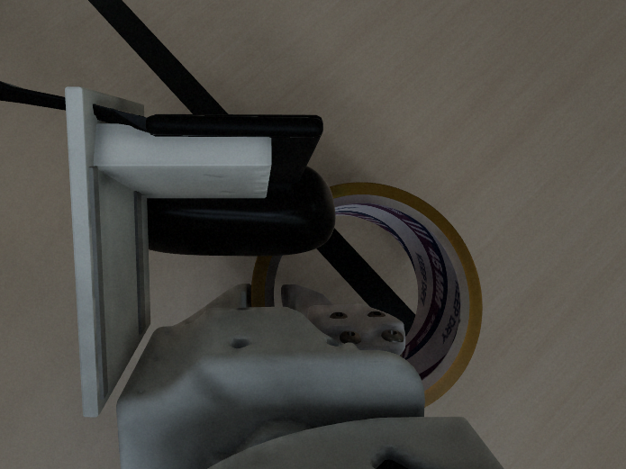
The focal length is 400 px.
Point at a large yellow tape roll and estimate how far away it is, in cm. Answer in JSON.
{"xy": [443, 345], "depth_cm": 16.8}
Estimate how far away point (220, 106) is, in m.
0.27
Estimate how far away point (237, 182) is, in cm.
8.9
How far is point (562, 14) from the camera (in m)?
0.28
